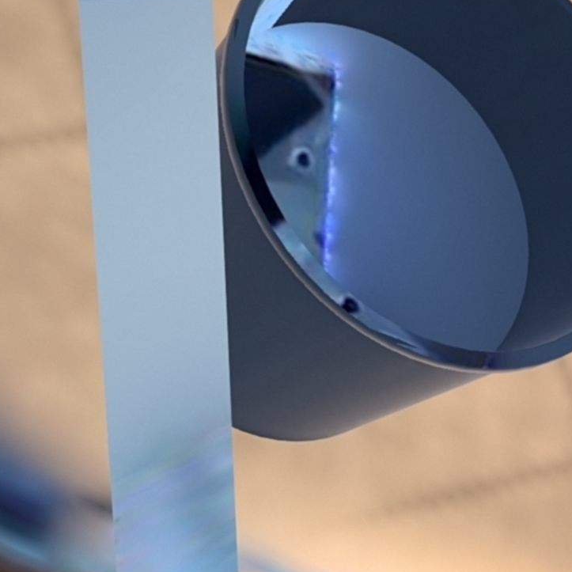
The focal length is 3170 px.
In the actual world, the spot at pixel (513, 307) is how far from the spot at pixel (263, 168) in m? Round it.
0.2 m
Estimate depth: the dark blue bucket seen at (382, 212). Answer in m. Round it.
2.0 m
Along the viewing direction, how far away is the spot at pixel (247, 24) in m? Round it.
1.9 m
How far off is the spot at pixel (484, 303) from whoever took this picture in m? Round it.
2.0 m
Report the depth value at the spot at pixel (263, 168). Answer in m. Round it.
2.0 m
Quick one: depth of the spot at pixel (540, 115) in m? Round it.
2.0 m
